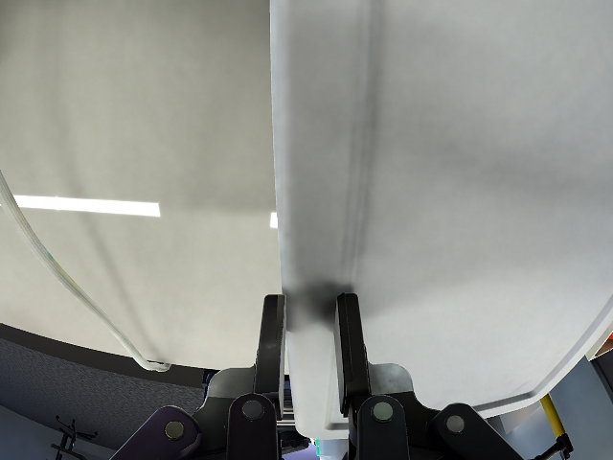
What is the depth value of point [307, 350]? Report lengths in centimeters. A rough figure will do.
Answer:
around 12 cm
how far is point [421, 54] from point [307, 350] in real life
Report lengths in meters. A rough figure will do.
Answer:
around 0.11 m
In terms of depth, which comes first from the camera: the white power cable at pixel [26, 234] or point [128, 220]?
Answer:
the white power cable at pixel [26, 234]
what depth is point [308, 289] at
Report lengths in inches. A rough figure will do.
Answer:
around 4 in
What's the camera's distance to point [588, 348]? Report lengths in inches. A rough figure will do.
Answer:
around 6 in
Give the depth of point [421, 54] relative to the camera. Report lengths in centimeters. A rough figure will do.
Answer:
around 6 cm
